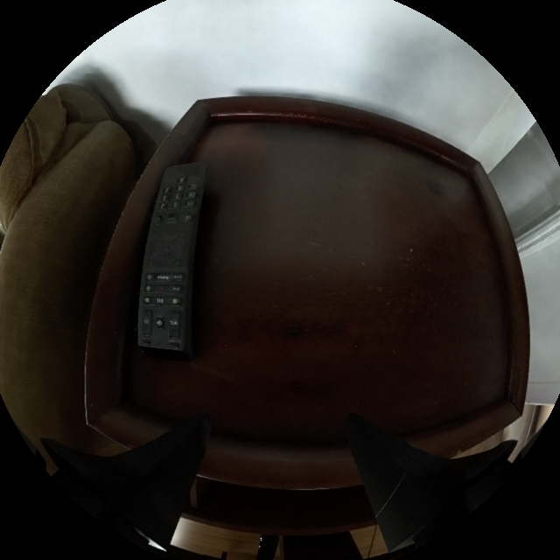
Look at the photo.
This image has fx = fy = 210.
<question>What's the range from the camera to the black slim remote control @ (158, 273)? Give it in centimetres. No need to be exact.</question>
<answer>The camera is 14 centimetres from the black slim remote control @ (158, 273).</answer>
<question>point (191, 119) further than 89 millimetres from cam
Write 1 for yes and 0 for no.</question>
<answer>1</answer>
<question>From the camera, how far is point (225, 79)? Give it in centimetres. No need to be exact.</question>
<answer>I'd estimate 25 centimetres.</answer>
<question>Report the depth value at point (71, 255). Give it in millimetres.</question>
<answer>It's about 202 millimetres away.</answer>
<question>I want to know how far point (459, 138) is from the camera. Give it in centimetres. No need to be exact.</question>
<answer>27 centimetres from the camera.</answer>
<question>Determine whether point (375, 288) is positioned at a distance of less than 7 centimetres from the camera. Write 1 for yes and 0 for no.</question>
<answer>0</answer>
